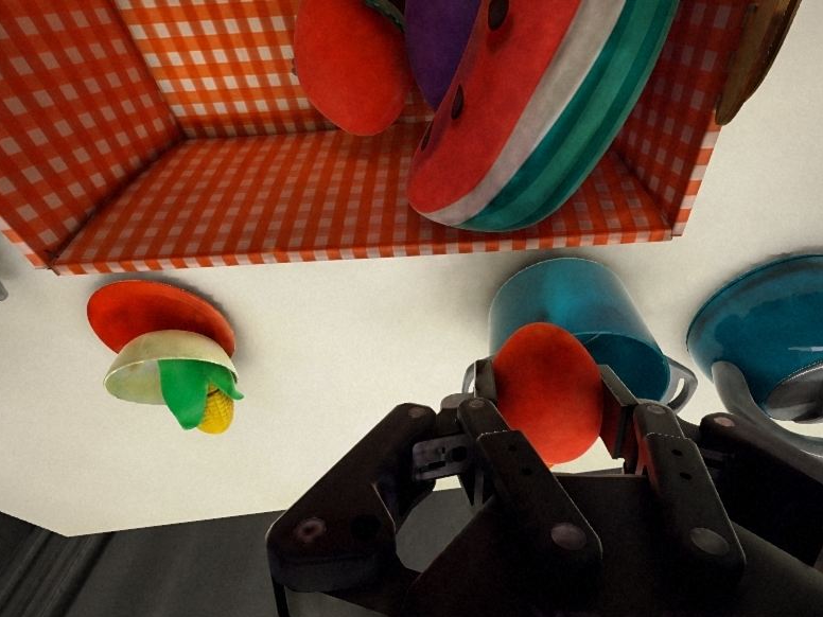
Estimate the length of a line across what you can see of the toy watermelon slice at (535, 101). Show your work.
Physical size ~ 5.1 cm
Opposite edges: (458, 67), (616, 136)
Apparent size = sqrt((616 - 458)**2 + (136 - 67)**2) = 172 px
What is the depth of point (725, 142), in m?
0.228
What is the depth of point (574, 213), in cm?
16.2
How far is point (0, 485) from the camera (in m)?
0.507
